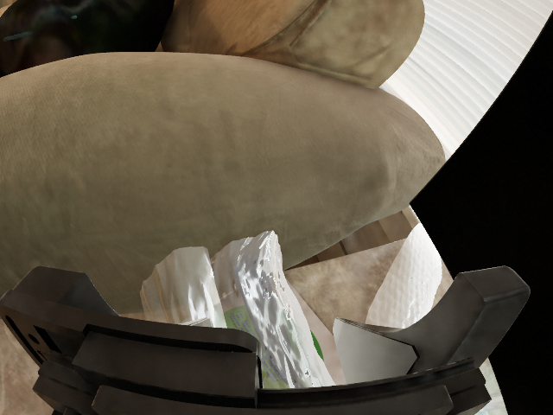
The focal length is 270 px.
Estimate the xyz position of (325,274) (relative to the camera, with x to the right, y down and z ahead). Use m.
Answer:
(0.057, 0.078, 0.303)

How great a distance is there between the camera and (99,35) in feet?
0.840

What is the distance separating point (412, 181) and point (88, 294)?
0.340 m

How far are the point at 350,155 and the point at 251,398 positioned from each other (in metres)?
0.234

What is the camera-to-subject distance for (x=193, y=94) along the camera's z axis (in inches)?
7.38

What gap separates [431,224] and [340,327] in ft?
0.543

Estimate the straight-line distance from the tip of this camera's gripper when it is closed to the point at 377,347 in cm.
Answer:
7.6

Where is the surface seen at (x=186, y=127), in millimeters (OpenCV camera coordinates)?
(-63, -56, 176)

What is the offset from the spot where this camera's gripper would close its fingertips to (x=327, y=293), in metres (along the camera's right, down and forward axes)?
(0.060, 0.027, 0.139)

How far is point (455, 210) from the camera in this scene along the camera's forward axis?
0.209 meters

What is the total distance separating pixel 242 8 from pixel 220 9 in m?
0.069

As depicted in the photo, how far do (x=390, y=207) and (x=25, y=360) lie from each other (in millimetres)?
422

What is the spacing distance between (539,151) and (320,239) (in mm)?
200

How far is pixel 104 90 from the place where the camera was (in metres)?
0.159

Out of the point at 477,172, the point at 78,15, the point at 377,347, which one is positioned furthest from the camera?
the point at 78,15

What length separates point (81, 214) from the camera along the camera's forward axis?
0.143 meters

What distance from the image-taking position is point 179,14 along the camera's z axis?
18.48 inches

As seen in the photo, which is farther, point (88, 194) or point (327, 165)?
point (327, 165)

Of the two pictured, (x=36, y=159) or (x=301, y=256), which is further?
(x=301, y=256)

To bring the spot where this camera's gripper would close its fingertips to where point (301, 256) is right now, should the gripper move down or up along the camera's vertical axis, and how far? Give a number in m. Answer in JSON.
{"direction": "up", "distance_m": 0.027}

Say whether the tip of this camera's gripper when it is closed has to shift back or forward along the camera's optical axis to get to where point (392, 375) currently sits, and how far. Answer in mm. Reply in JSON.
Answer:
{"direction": "back", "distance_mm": 77}

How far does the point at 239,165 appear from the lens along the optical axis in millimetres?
187

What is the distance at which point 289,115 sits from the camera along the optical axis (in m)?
0.219

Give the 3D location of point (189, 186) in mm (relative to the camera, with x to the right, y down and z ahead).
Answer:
(-57, -14, 171)

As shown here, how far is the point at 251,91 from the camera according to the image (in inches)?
8.38

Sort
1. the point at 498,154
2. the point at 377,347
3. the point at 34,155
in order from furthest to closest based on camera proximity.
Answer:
the point at 498,154 → the point at 34,155 → the point at 377,347

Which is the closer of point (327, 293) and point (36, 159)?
point (36, 159)
